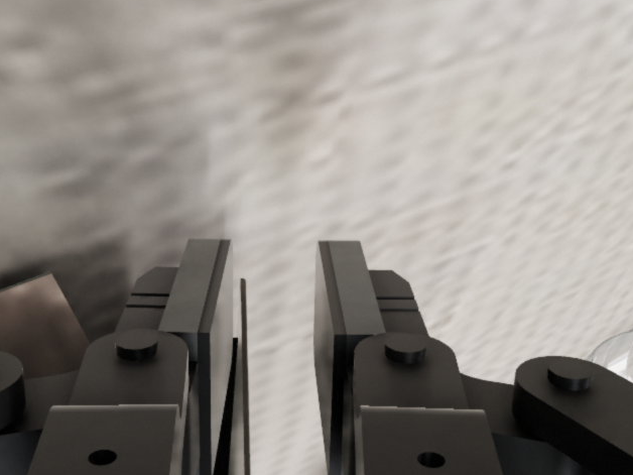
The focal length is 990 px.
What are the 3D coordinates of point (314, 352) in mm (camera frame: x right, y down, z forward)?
(0, 19, 162)

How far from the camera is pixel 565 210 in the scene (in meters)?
0.259

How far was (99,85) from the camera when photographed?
14.1cm

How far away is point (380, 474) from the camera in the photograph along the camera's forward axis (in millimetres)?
85

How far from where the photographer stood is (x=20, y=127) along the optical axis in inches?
5.51

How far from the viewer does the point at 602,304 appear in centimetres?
33.2

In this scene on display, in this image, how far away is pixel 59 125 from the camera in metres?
0.143

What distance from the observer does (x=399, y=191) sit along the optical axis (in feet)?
0.681

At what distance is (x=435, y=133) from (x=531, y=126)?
0.029 meters

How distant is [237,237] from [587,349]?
0.211m

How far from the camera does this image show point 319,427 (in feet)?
0.937

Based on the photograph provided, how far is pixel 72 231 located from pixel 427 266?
4.11 inches

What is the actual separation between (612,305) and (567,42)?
0.162 m

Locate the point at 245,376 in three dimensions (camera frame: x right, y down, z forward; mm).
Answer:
(-12, 23, 160)

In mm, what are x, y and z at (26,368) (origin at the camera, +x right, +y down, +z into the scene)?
(-45, 20, 153)

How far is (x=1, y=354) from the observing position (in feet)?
0.376
